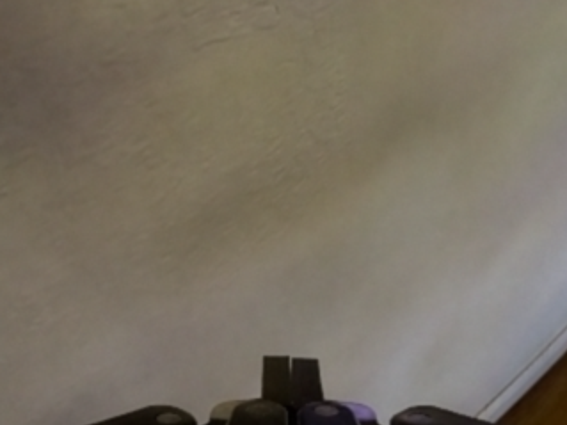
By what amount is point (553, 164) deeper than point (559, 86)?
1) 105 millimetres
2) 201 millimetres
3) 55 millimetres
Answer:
1
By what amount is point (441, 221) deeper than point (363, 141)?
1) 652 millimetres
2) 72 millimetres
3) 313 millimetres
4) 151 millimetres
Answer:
4
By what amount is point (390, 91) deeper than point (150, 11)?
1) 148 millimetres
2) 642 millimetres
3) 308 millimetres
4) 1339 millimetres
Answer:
1
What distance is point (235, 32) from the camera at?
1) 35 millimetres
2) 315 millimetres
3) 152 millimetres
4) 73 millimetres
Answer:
2
